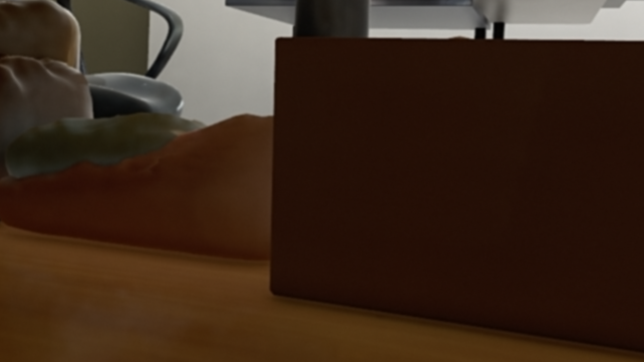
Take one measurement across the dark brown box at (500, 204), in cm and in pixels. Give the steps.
Physical span ≈ 21.6 cm
Edges: (498, 329), (504, 39)
Span in pixels = √((504 - 498)² + (329 - 39)²) = 290 px
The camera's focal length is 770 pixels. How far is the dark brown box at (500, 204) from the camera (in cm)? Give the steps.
Distance from the camera = focal length · physical span / span in pixels = 770 · 21.6 / 290 = 57.4 cm
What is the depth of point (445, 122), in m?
0.576
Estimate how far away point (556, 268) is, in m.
0.555
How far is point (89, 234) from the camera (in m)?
0.816
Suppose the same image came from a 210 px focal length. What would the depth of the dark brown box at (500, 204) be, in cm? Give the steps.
Distance from the camera = focal length · physical span / span in pixels = 210 · 21.6 / 290 = 15.6 cm
